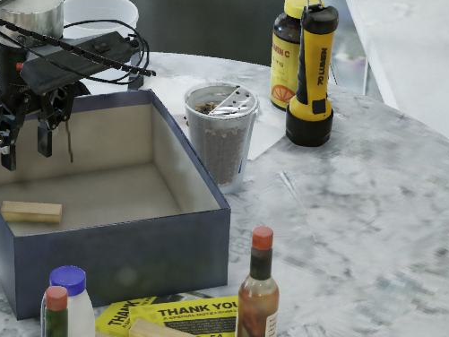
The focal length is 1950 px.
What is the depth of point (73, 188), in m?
2.597
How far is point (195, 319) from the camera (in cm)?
235.4
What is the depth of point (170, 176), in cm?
258.4
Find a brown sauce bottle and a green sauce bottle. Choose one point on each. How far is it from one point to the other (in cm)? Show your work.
Brown sauce bottle: pixel (262, 288), depth ≈ 222.8 cm
Green sauce bottle: pixel (56, 322), depth ≈ 209.6 cm
Difference in the image plane ≈ 22.7 cm
Depth difference = 222.8 − 209.6 = 13.2 cm
Straight-line distance = √(difference in the image plane² + depth difference²) = √(22.7² + 13.2²) = 26.3 cm
